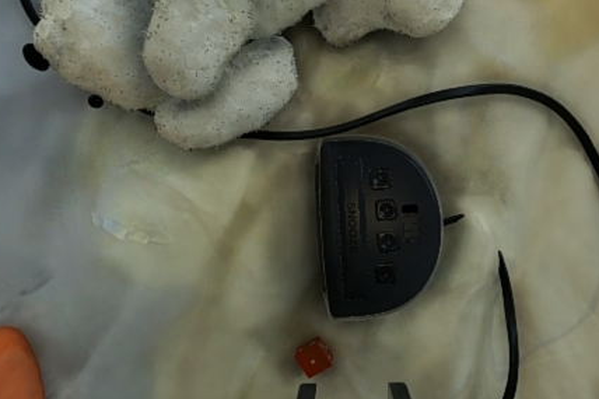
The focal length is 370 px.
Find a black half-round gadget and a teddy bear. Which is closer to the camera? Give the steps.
Black half-round gadget: at (357, 261), depth ~ 18.0 cm
Teddy bear: at (125, 45), depth ~ 15.6 cm
Depths: 15.6 < 18.0
Closer to the camera: teddy bear
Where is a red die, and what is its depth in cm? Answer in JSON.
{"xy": [312, 363], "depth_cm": 20.7}
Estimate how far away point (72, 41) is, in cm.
15.3
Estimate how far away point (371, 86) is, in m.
0.213
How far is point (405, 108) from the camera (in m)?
0.168
